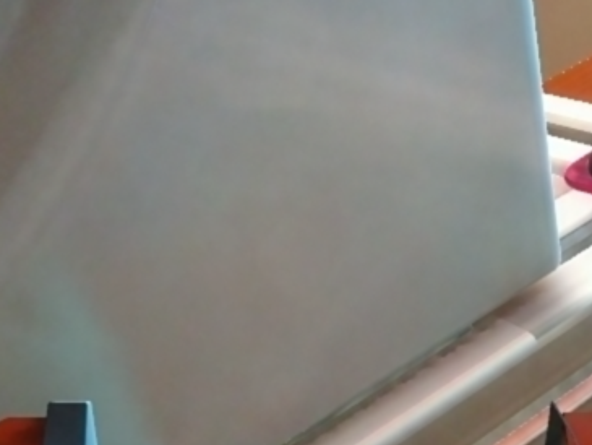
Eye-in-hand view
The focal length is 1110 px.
Using depth, how far is the surface at <265, 90> from the surface at <490, 39>? Roughly is fine. -> About 0.05 m, straight-line.
Using depth, how far is the surface at <133, 195> from the surface at <20, 393>? Roughly is fine. -> About 0.04 m, straight-line.
Using depth, how far is the surface at <539, 234> from the surface at <13, 366>? Roughly is fine. -> About 0.12 m, straight-line.
Guess how far the surface at <539, 234> is from the lens. Roughly is fine. -> Roughly 0.24 m from the viewpoint.
